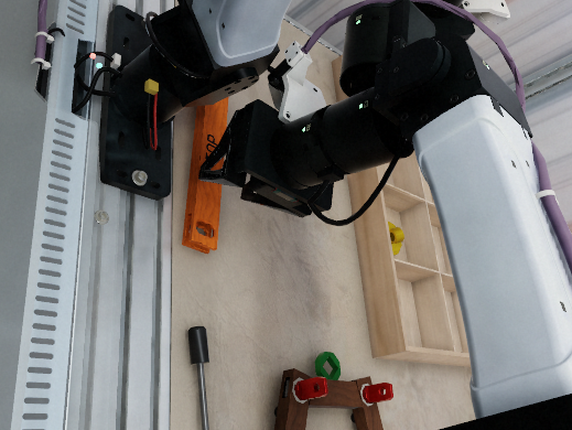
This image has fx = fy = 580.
[INFO] the red block at (374,397) distance from viewpoint: 62.4 cm
[INFO] distance camera to the dark brown wooden structure at (347,393): 61.4 cm
[INFO] foreground pick, the rod at (197,346) vs the point at (484,124): the point at (484,124)
[INFO] the point at (494,197) observed depth: 30.9 cm
[INFO] estimated depth of the point at (158,6): 64.6 cm
